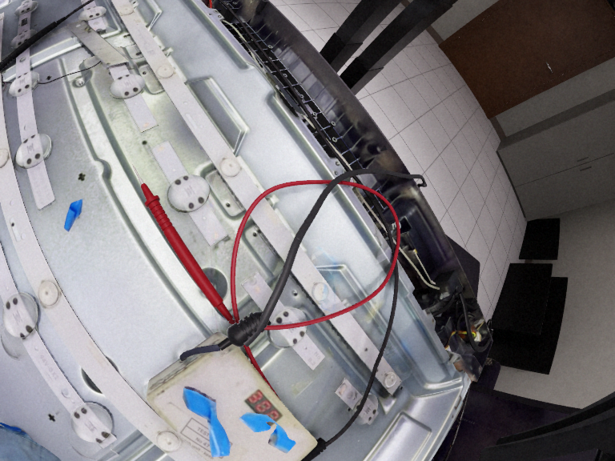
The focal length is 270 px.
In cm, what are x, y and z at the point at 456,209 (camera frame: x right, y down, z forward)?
(101.4, -14.5, 161.7)

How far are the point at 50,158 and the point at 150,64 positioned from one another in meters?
0.111

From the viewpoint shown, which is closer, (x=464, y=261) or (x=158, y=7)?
(x=158, y=7)

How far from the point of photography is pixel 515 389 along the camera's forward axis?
1194 mm

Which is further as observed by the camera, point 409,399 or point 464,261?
point 464,261

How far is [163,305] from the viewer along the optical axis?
0.135m

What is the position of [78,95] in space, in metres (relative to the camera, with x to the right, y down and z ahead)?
(-0.178, -0.105, 0.132)

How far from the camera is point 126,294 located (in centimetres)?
12.5

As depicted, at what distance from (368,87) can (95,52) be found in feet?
5.328

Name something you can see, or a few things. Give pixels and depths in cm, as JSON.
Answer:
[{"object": "white led strip", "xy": [225, 169], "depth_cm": 17.3}, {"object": "beige led tester box", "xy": [215, 377], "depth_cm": 11.1}, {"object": "grey metal blade", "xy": [99, 50], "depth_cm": 13.6}]

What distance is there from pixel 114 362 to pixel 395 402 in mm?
229

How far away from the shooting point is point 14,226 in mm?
90

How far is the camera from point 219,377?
0.112m

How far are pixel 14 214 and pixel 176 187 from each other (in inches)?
4.58

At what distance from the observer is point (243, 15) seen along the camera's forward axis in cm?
22.8

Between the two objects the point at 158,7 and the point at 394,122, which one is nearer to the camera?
the point at 158,7

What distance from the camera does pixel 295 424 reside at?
0.398 ft

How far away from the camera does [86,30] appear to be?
0.426 ft
